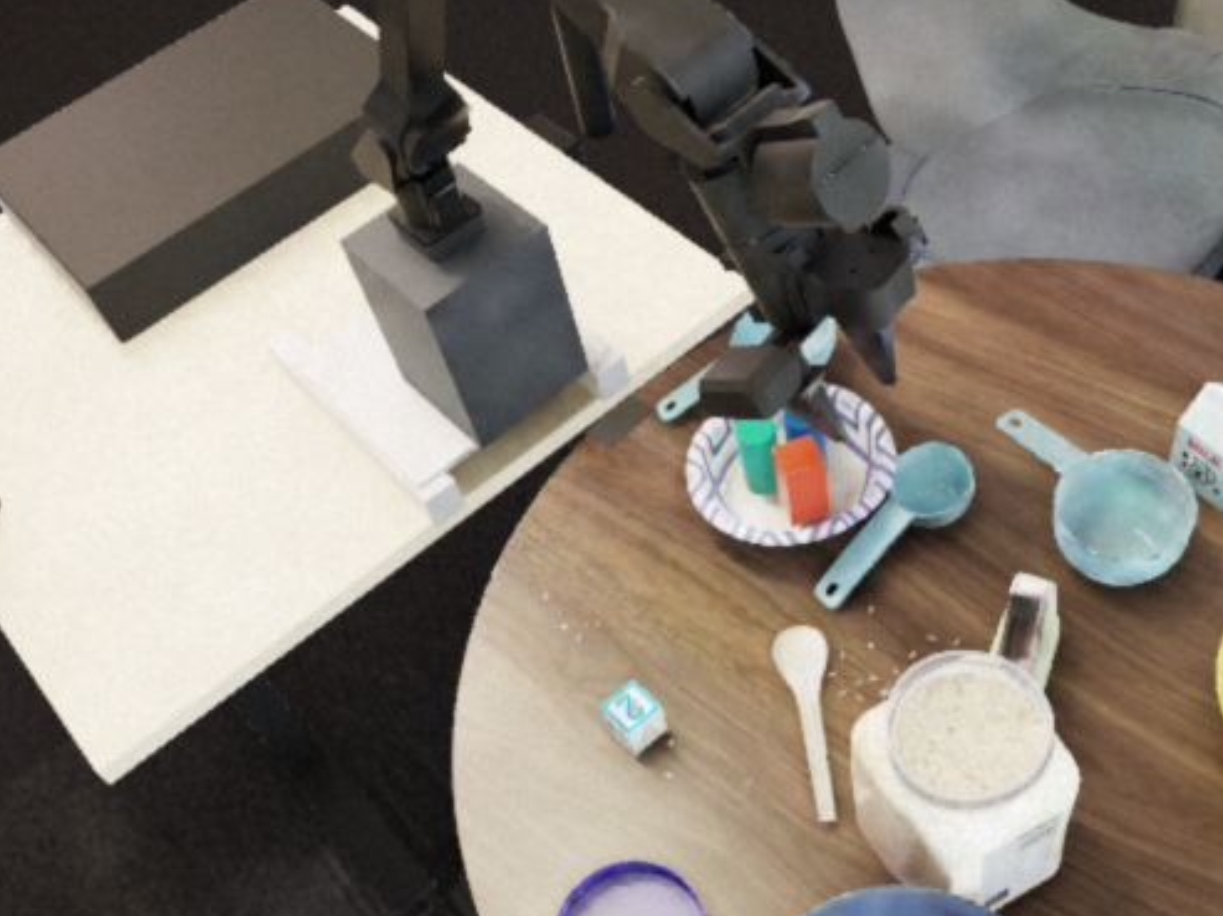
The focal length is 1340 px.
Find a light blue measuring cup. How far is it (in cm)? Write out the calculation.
Location: (1097, 495)
Endpoints: (1067, 558), (1103, 451)
Size in the image = √((1103 - 1067)² + (558 - 451)²) = 113 px
Real size ≈ 7.9 cm
Distance = focal length × real size / size in the image = 1340 × 7.9 / 113 = 93.7 cm
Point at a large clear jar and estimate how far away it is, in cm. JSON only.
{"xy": [966, 803], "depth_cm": 68.2}
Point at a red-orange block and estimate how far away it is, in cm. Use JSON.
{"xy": [807, 477], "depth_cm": 92.9}
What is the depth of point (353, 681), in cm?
227.0
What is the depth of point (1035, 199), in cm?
203.5
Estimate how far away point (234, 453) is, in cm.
144.6
